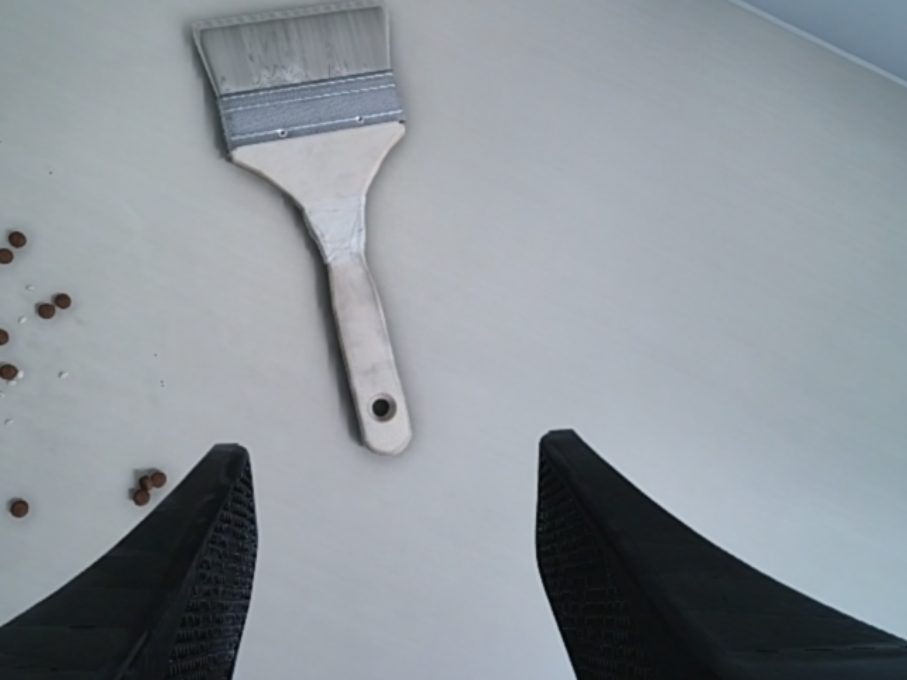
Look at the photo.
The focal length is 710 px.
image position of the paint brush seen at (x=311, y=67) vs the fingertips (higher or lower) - higher
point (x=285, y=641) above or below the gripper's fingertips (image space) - below
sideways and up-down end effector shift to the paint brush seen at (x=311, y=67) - left 3.4 centimetres, up 5.1 centimetres
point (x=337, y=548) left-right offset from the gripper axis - left 1.9 centimetres
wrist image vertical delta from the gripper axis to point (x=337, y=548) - down 16.2 centimetres
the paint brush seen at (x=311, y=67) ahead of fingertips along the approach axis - 28.3 centimetres
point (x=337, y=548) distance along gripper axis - 17.1 centimetres
